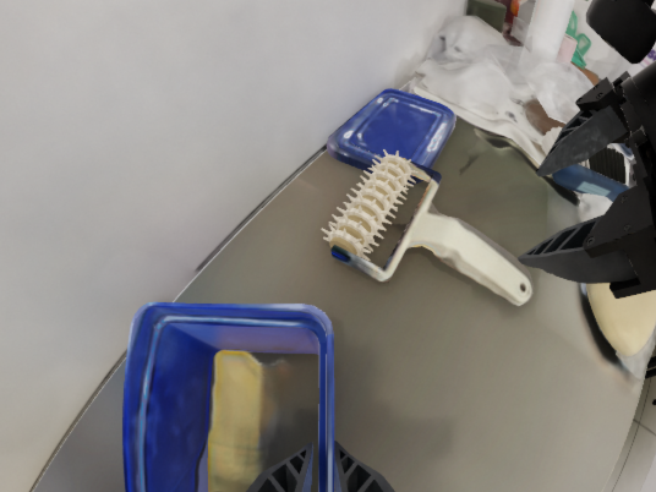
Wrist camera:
The direct distance between the white spiked dough roller located at column 350, row 231 and the white cloth located at column 481, row 93 works out to 29 centimeters.
Of the blue plastic tub located at column 165, row 411 and the white spiked dough roller located at column 350, row 231, the camera is farther from the white spiked dough roller.
Between the white cloth located at column 481, row 93 and the point at column 201, row 419, the one closer to the camera is the point at column 201, row 419.
The point at column 174, row 387 is at a depth of 14 centimeters.
Judging by eye, the point at column 245, row 413 is 17 centimeters from the camera.
When the point at column 471, row 107 and the point at column 608, row 85 are compared by camera distance, the farther is the point at column 471, row 107.
Along the camera's viewing axis, the point at column 586, row 151 is 13 centimeters out.
Straight-line distance, the point at column 157, row 329 to the blue plastic tub located at column 165, row 411: 5 centimeters.
